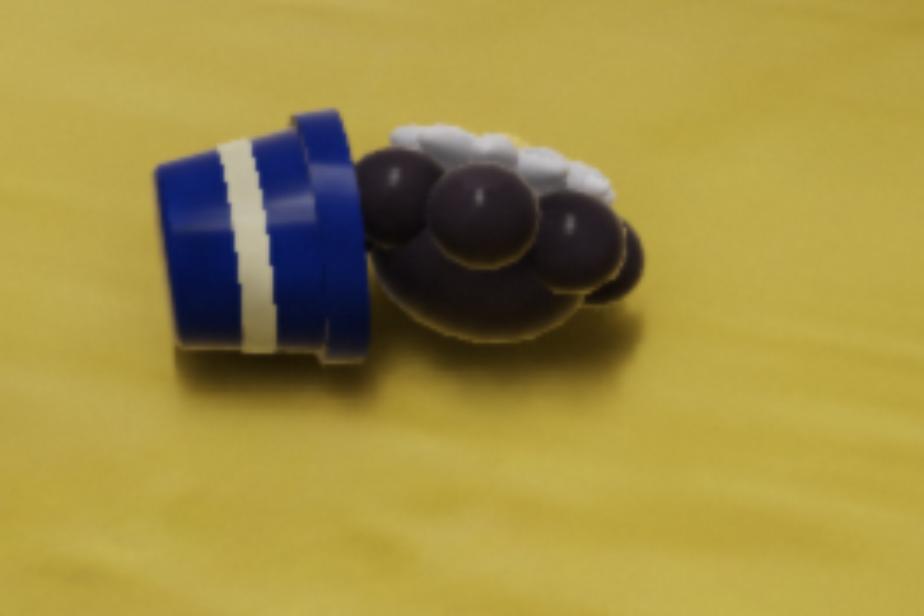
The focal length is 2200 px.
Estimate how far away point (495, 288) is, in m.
0.204
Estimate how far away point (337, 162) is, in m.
0.201
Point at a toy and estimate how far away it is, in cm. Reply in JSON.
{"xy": [467, 232], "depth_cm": 19.9}
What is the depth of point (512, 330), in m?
0.209
